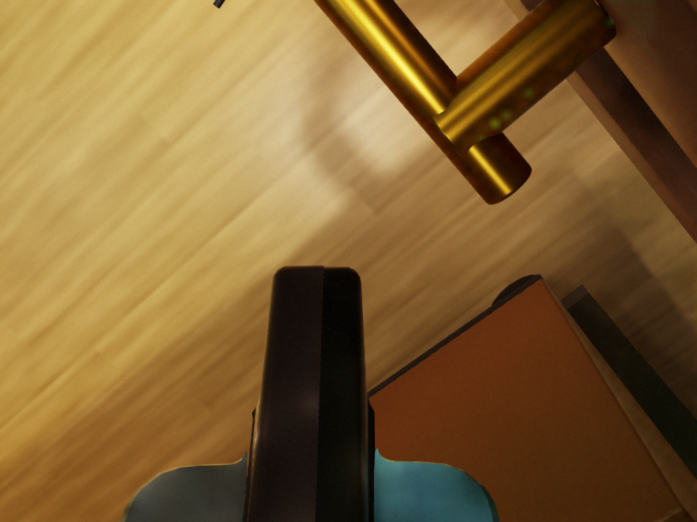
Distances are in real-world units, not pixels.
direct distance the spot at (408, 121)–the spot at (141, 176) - 0.333 m.
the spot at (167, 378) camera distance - 1.030 m.
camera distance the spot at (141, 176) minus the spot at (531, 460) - 0.346 m.
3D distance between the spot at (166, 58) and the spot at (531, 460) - 0.607 m.
